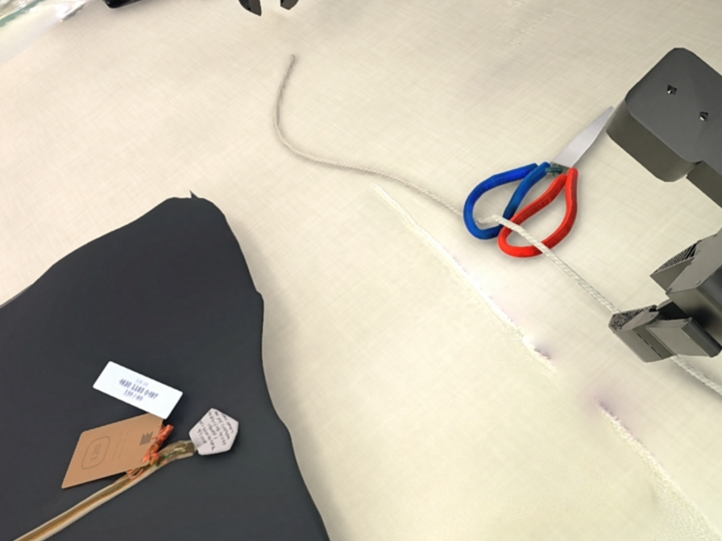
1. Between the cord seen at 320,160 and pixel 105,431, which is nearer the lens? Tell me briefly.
Pixel 105,431, I think.
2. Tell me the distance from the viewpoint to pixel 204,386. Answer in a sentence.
The depth is 657 mm.
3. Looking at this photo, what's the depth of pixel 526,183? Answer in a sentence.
It's 727 mm away.
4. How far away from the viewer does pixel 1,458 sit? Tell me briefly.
701 mm or so.
